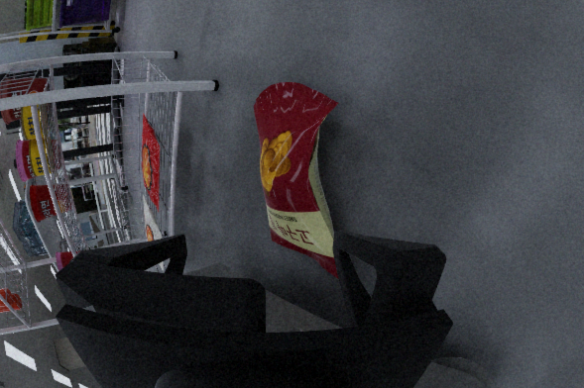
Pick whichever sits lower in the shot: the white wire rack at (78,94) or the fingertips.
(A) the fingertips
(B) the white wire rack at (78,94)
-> A
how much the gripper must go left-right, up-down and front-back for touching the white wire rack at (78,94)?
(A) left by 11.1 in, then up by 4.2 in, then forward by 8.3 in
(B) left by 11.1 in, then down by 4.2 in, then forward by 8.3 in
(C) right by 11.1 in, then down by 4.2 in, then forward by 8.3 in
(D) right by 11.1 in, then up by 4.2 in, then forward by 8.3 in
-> A
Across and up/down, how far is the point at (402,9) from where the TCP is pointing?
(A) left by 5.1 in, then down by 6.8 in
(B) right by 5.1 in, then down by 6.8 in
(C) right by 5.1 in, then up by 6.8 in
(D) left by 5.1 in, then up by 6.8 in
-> C
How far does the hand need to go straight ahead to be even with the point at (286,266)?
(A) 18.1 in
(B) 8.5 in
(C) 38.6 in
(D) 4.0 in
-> B
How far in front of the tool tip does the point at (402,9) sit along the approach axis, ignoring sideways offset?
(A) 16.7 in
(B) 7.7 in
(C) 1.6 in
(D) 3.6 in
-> D
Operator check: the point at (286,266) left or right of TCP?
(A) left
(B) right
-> B
